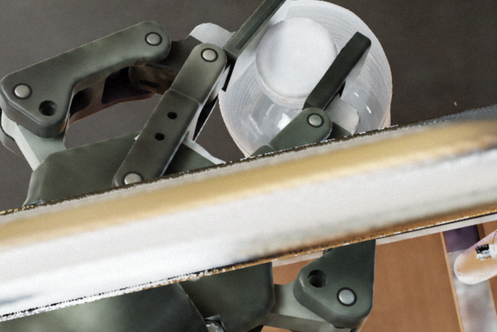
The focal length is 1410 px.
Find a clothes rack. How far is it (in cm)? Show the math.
Location: (354, 173)
Edges: (288, 148), (311, 252)
Size in pixels = sqrt((311 - 288)^2 + (252 - 148)^2) = 107 px
True size ≈ 2.0 cm
Distance from the camera = focal length * true size / size in pixels = 1410 * 2.0 / 107 = 26.4 cm
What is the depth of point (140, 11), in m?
0.710
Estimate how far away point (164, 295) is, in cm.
38.6
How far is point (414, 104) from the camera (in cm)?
69.5
